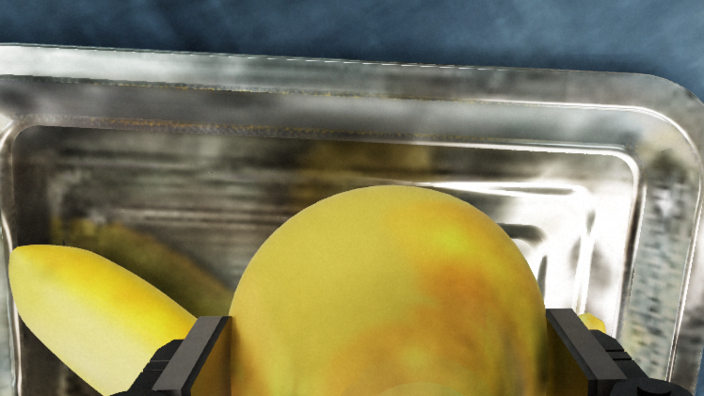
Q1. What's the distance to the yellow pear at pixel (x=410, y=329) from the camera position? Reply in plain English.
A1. It's roughly 10.6cm from the lens.

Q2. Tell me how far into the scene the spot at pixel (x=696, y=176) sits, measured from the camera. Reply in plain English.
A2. Depth: 21.1cm.

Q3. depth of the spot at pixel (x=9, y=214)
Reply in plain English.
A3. The camera is 23.4cm from the spot at pixel (x=9, y=214).

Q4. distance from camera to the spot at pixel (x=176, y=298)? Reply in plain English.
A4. 23.8cm.

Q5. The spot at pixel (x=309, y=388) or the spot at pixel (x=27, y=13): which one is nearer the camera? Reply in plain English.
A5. That's the spot at pixel (x=309, y=388).

